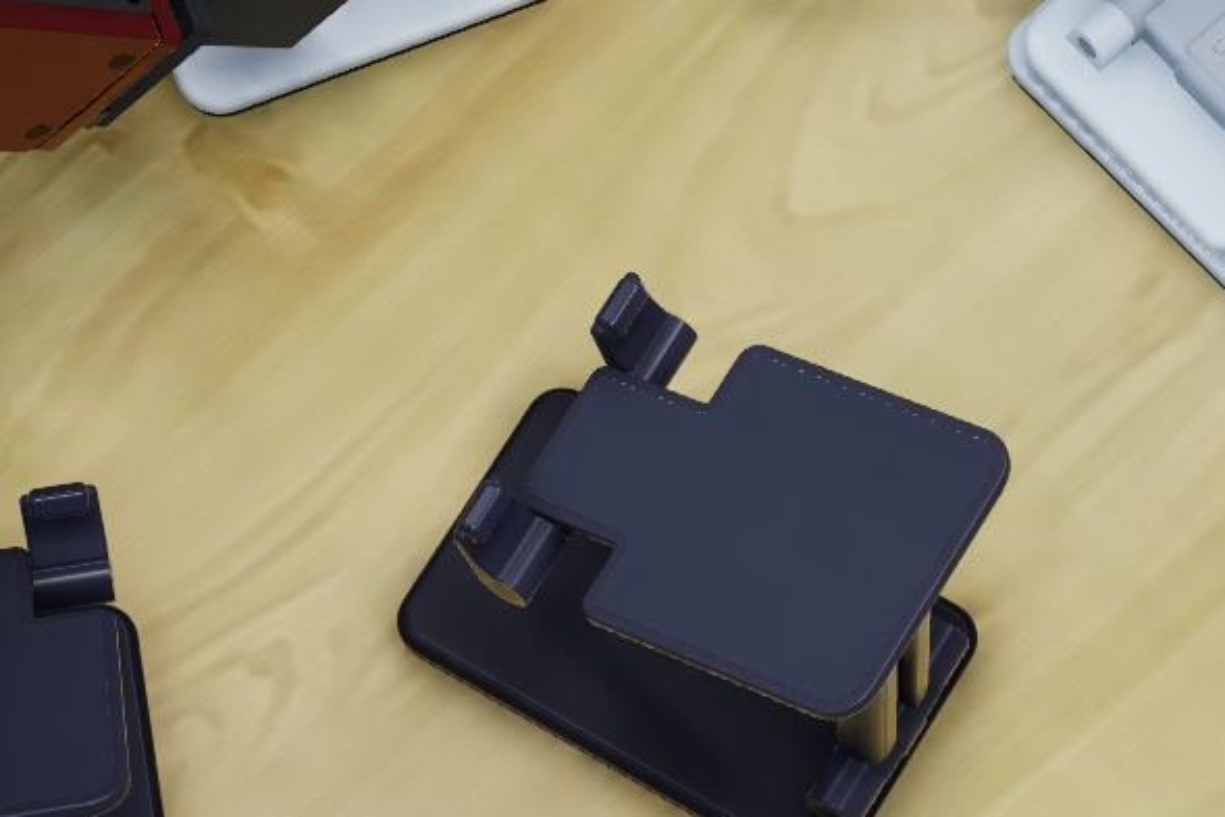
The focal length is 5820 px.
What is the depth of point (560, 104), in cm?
129.3
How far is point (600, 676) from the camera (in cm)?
123.9
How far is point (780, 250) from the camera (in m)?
1.283
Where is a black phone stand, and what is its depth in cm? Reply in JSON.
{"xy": [820, 564], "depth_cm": 113.8}
